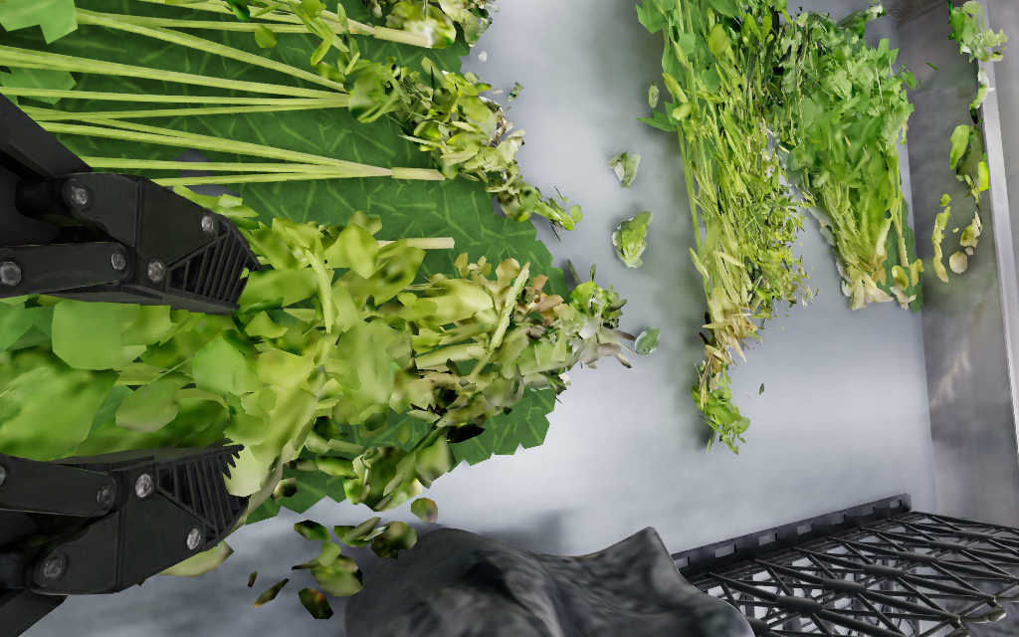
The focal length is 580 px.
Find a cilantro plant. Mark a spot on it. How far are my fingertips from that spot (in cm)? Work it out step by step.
Where the fingertips would meet: pixel (247, 396), depth: about 19.1 cm
Cilantro plant: pixel (56, 378), depth: about 14.5 cm
Forward = object depth - fingertip depth = 14.5 - 19.1 = -4.6 cm
Right of the fingertips: about -2.7 cm
Down from the fingertips: about -1.1 cm
Total distance = sqrt(forward^2 + right^2 + down^2) = sqrt((-4.6)^2 + (-2.7)^2 + (-1.1)^2) = 5.4 cm
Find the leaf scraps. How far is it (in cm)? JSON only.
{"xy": [624, 162], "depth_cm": 33.9}
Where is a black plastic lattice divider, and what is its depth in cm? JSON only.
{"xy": [698, 574], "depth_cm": 34.5}
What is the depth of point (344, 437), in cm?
18.1
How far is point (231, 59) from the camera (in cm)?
22.9
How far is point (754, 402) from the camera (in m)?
0.393
